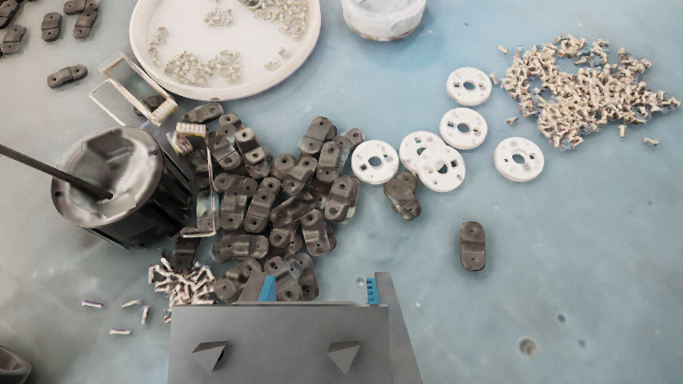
Question: Given the white disc near <528, 148> and the white round tray near <256, 36>, return the one farther from the camera.
1. the white round tray
2. the white disc
Answer: 1. the white round tray

Question: Given the surface at <92, 235> and the grey-brown clamp near <61, 77>, return the one farther from the camera.
1. the grey-brown clamp near <61, 77>
2. the surface at <92, 235>
Answer: 1. the grey-brown clamp near <61, 77>

Question: Given the surface at <445, 284> and the surface at <76, 115>, return the one farther from the camera.
1. the surface at <76, 115>
2. the surface at <445, 284>
Answer: 1. the surface at <76, 115>

